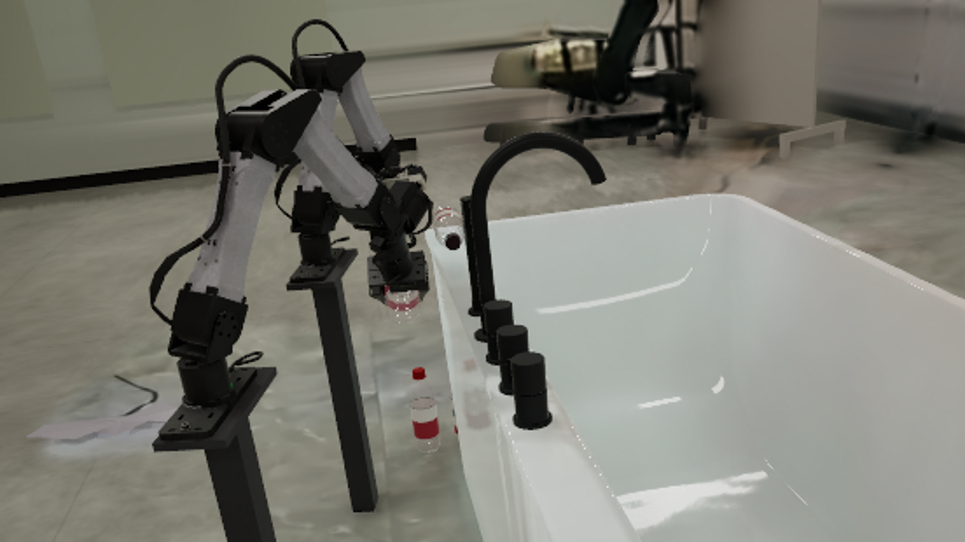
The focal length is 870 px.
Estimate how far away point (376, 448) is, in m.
2.23
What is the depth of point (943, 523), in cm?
133.2
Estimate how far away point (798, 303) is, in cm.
175.3
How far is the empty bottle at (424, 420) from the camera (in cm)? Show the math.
Real size ~ 22.5 cm
Edge pixels: (417, 367), (429, 452)
Size in the image = sqrt((429 - 417)**2 + (452 - 367)**2) = 86 px
Distance from the camera = focal length * real size / size in the image = 870 * 22.5 / 86 = 227.6 cm
